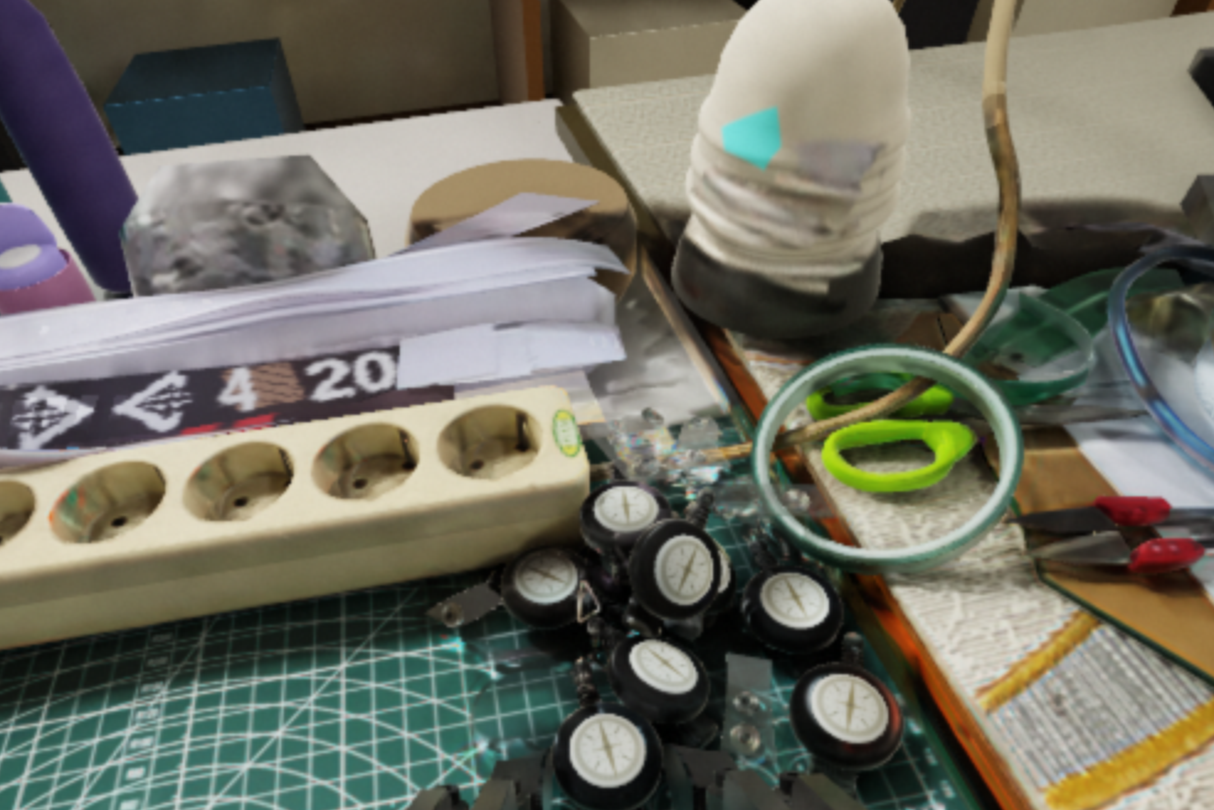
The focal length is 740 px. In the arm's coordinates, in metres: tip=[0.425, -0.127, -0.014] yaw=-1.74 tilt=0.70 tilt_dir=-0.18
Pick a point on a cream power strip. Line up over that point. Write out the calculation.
Cream power strip: at (139, 544)
Spot straight below the gripper: (607, 761)
Error right in the picture ~ -0.150 m
Error up in the picture ~ 0.062 m
Picture right, in the arm's axes = (cos(yaw), sin(yaw)) = (cos(-1.74), sin(-1.74)) = (-0.168, -0.986)
Picture up, in the arm's axes = (-sin(yaw), cos(yaw)) = (0.986, -0.168)
Move = error right * picture right + error up * picture up = -0.150 * (-0.168, -0.986) + 0.062 * (0.986, -0.168) = (0.086, 0.137) m
Goal = tip + move = (0.425, -0.127) + (0.086, 0.137) = (0.511, 0.010) m
Distance to move = sqrt(0.086**2 + 0.137**2) = 0.162 m
Lined up before moving (within 0.02 m)? 0.162 >= 0.02, so no
